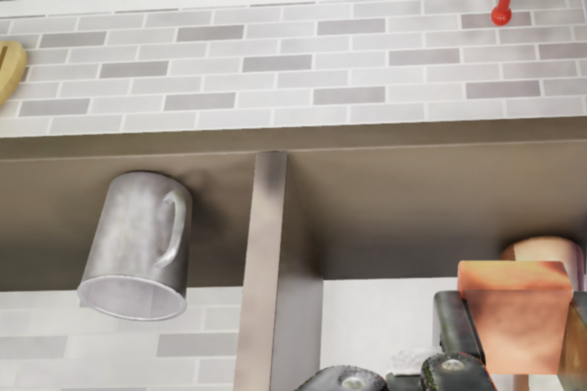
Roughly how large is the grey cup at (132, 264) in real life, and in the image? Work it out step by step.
True span ≈ 5.9 cm
Opposite edges: (130, 319), (138, 171)
Span in the image = √((138 − 130)² + (319 − 171)²) = 148 px
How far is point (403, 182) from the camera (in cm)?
27.4
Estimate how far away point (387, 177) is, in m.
0.27
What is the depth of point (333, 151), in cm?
25.7
